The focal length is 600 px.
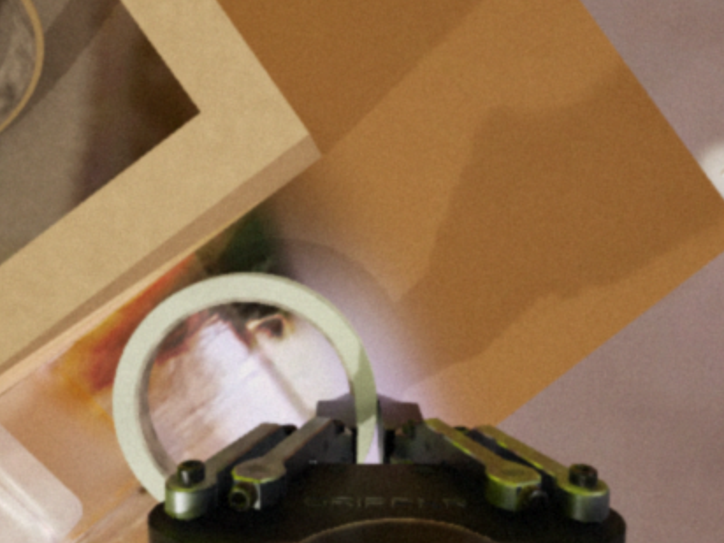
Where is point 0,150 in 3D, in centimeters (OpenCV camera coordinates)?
(-12.6, -4.2, 20.5)

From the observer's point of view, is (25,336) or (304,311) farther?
(304,311)

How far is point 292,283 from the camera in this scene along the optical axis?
0.215 meters

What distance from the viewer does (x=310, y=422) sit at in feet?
0.493

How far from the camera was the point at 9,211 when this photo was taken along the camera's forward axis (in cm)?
20.7

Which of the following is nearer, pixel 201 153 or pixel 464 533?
pixel 464 533

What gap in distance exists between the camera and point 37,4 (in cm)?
20.2

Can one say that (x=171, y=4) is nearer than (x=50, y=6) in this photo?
Yes

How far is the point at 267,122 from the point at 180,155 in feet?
0.065

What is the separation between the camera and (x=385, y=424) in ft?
0.579

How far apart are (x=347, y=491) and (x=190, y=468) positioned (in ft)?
0.110

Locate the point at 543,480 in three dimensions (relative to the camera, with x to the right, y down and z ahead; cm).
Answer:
(3.8, 4.4, 12.6)

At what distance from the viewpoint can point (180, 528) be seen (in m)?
0.110

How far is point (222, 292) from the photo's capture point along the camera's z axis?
0.213m

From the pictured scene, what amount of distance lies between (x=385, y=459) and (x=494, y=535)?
0.065m

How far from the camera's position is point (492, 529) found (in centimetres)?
11.3

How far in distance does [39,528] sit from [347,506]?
148 mm

